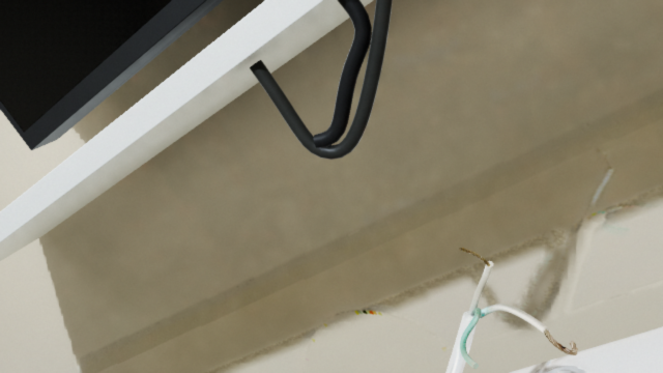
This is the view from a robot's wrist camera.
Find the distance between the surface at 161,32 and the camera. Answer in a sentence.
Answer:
Its depth is about 20.2 in.
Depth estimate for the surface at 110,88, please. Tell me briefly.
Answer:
Roughly 22.6 in.
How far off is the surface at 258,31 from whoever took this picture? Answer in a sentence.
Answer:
It's about 13.8 in away.
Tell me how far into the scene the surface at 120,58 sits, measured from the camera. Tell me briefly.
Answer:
Maybe 21.1 in.
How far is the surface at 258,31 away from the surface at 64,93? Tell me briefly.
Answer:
Roughly 12.1 in in a straight line.
